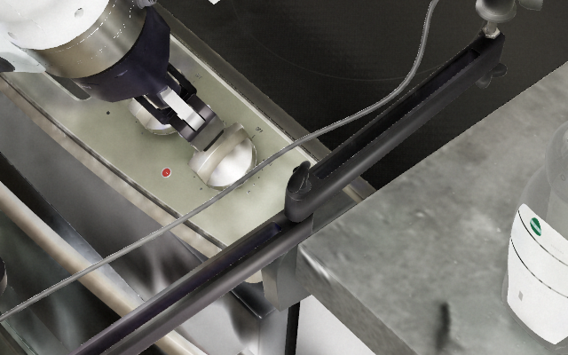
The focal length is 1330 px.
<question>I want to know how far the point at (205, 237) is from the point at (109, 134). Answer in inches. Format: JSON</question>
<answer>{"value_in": 5.2}</answer>
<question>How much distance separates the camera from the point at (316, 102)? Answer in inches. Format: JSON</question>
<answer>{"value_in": 43.4}</answer>
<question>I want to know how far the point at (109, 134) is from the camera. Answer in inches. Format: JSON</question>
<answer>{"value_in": 44.3}</answer>
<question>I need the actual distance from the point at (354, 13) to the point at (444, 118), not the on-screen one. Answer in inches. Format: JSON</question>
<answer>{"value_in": 5.6}</answer>
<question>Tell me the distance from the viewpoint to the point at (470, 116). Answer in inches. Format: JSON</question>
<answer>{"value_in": 43.3}</answer>
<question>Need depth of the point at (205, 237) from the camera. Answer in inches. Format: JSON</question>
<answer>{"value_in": 42.1}</answer>
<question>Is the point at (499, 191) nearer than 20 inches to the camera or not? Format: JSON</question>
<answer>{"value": false}</answer>
